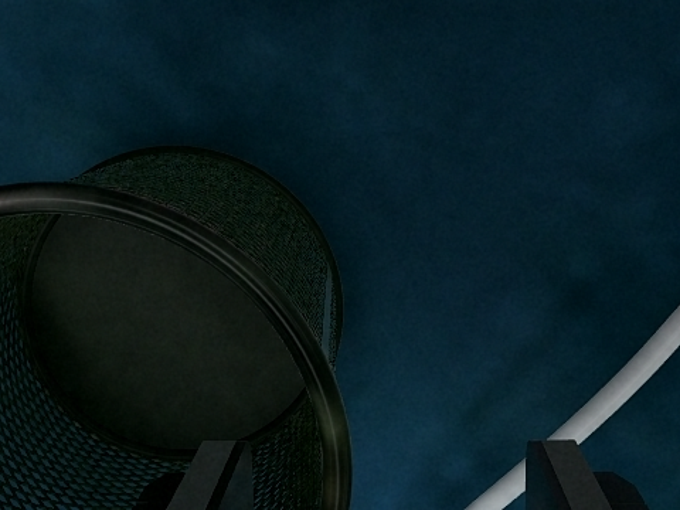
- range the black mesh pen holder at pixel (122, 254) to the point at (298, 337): 0.109 meters.
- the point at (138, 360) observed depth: 0.251 meters.
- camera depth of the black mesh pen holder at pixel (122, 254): 0.246 meters.
